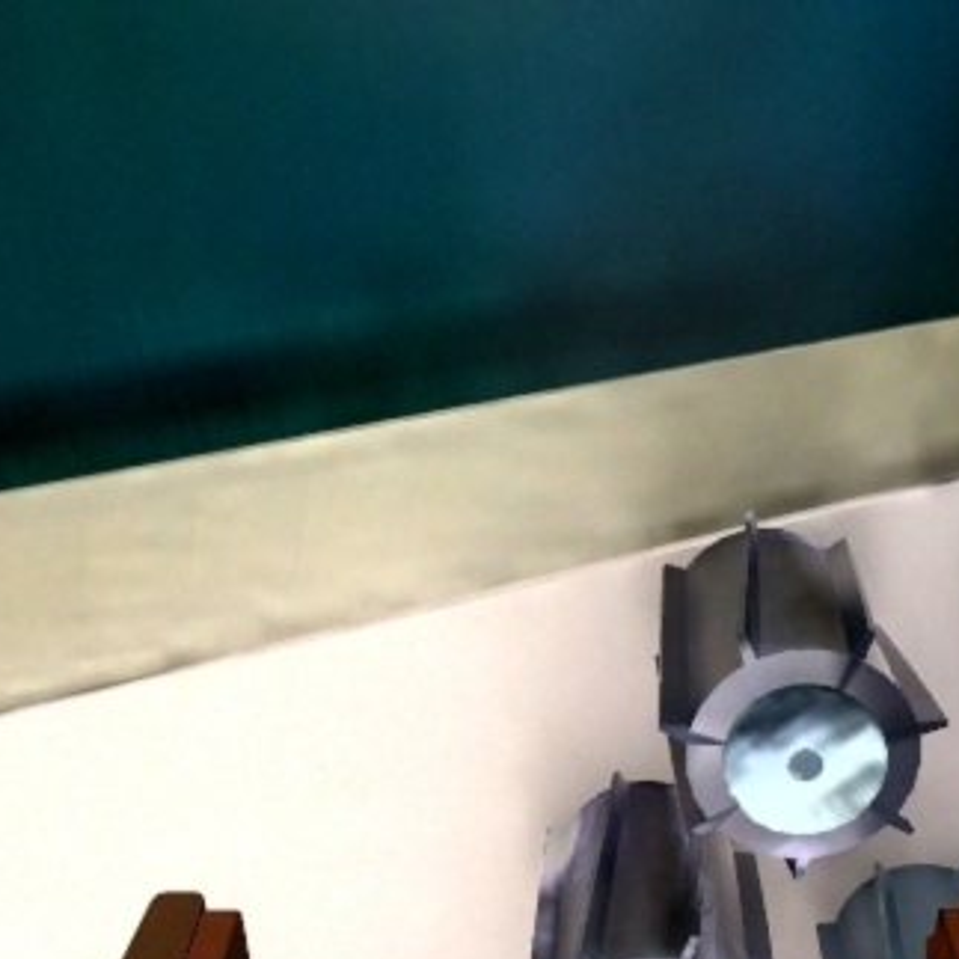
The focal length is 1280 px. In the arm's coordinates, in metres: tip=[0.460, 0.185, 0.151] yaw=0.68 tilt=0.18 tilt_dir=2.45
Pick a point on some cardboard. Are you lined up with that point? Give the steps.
Cardboard: pixel (173, 571)
Spot straight below the gripper: (604, 449)
Gap right in the picture: about -0.097 m
Gap up in the picture: about -0.029 m
Picture right, in the arm's axes = (cos(yaw), sin(yaw)) = (cos(0.68), sin(0.68)) = (0.778, 0.629)
Picture up, in the arm's axes = (-sin(yaw), cos(yaw)) = (-0.629, 0.778)
Move = gap right * picture right + gap up * picture up = -0.097 * (0.778, 0.629) + (-0.029) * (-0.629, 0.778) = (-0.057, -0.084) m
Target = tip + move = (0.460, 0.185) + (-0.057, -0.084) = (0.403, 0.101) m
Distance to move = sqrt((-0.057)^2 + (-0.084)^2) = 0.102 m
Lined up (within 0.02 m)? 0.102 >= 0.02, so no
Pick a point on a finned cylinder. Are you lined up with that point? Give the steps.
Finned cylinder: pixel (758, 705)
Spot straight below the gripper: (604, 449)
Gap right in the picture: about 0.027 m
Gap up in the picture: about -0.024 m
Picture right, in the arm's axes = (cos(yaw), sin(yaw)) = (cos(0.68), sin(0.68)) = (0.778, 0.629)
Picture up, in the arm's axes = (-sin(yaw), cos(yaw)) = (-0.629, 0.778)
Move = gap right * picture right + gap up * picture up = 0.027 * (0.778, 0.629) + (-0.024) * (-0.629, 0.778) = (0.036, -0.002) m
Target = tip + move = (0.460, 0.185) + (0.036, -0.002) = (0.496, 0.183) m
Distance to move = sqrt(0.036^2 + (-0.002)^2) = 0.036 m
Lined up (within 0.02 m)? 0.036 >= 0.02, so no
